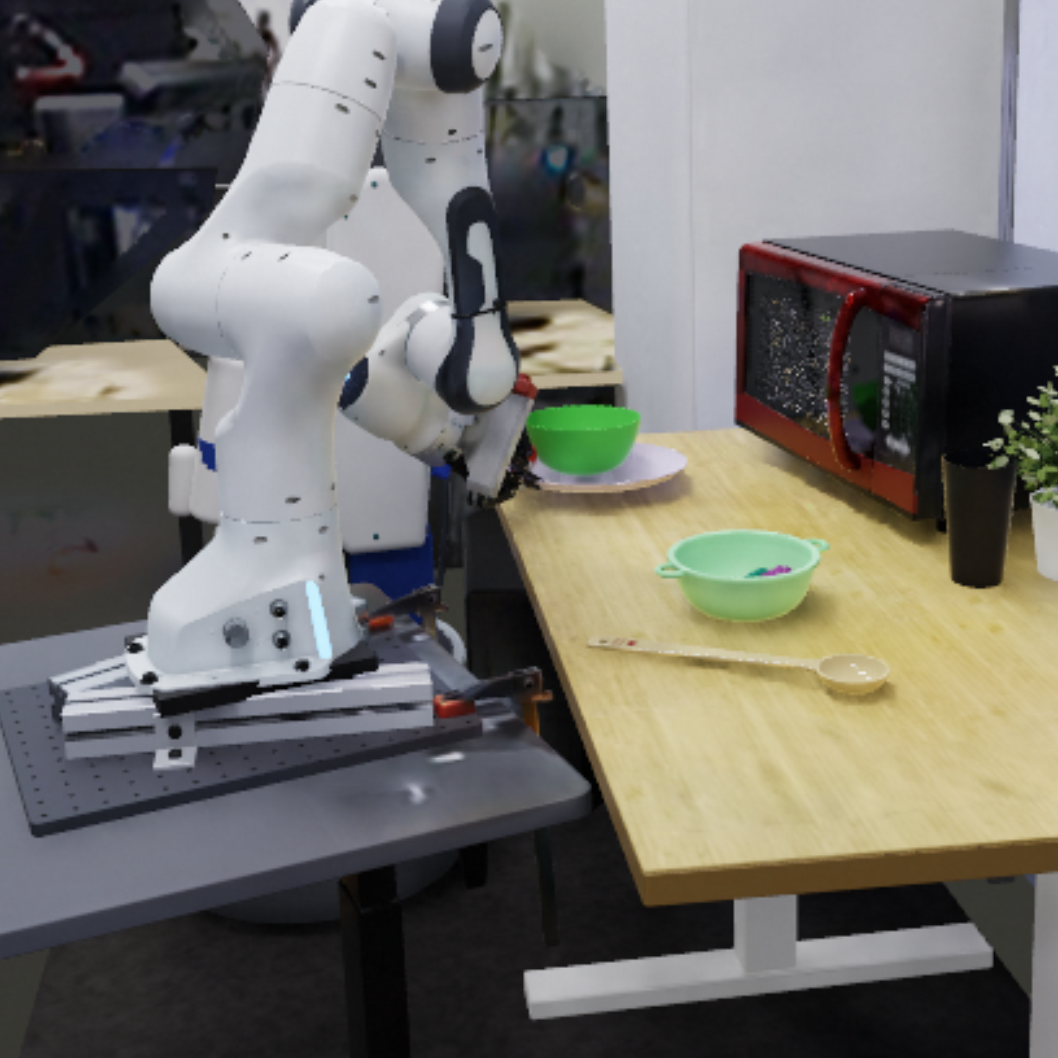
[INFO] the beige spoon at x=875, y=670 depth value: 1.4 m
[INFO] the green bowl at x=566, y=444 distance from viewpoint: 2.0 m
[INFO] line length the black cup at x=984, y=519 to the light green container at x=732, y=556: 0.3 m
